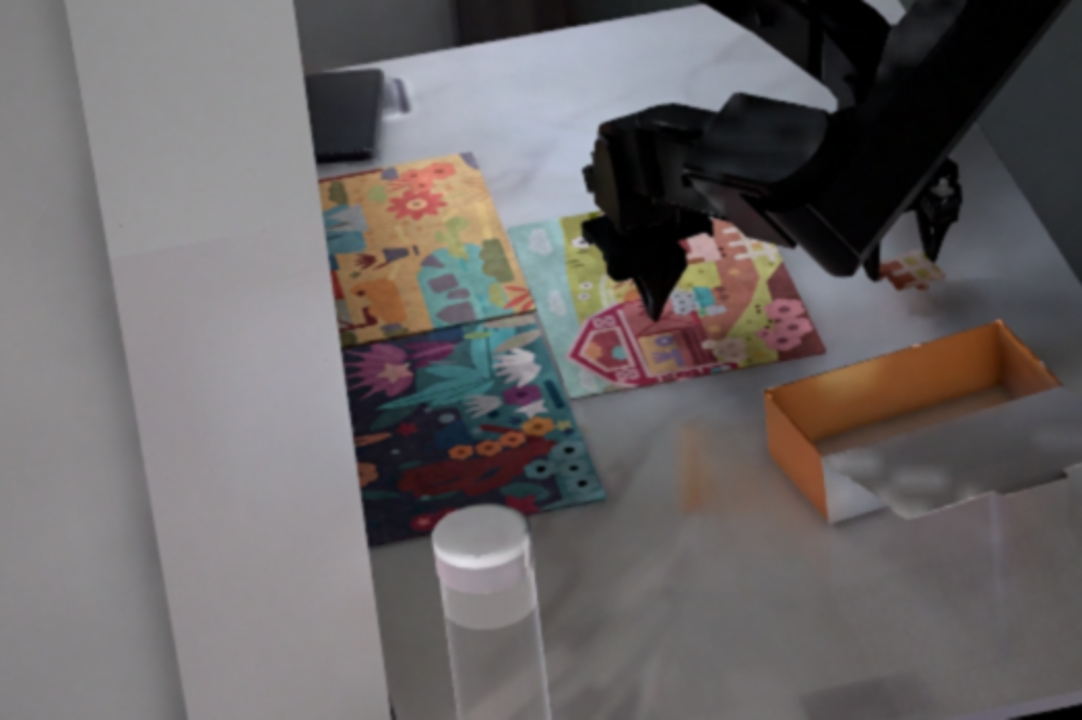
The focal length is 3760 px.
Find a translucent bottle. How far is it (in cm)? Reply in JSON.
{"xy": [480, 634], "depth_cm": 275.7}
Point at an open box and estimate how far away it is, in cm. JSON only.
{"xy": [971, 415], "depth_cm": 309.2}
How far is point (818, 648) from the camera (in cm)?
295.5
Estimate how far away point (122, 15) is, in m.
2.502
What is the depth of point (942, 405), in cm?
322.6
